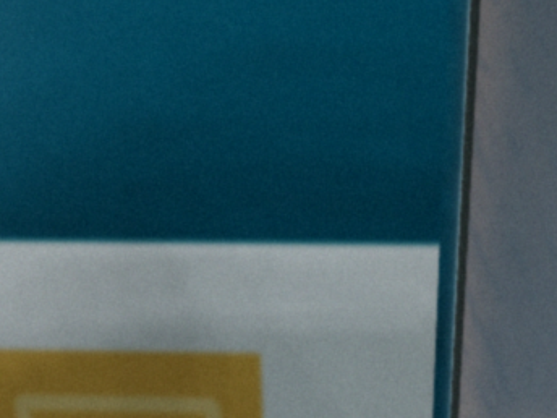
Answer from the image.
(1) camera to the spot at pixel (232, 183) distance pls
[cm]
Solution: 3.6 centimetres.
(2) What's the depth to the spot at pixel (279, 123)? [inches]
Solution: 1.4 inches.
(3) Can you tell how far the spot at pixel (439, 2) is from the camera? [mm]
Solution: 34 millimetres.
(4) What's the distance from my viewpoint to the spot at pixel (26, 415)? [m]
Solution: 0.040 metres.
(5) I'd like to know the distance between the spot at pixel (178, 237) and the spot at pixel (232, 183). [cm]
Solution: 0.2 centimetres.
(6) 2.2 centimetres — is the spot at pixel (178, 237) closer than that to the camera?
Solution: No.
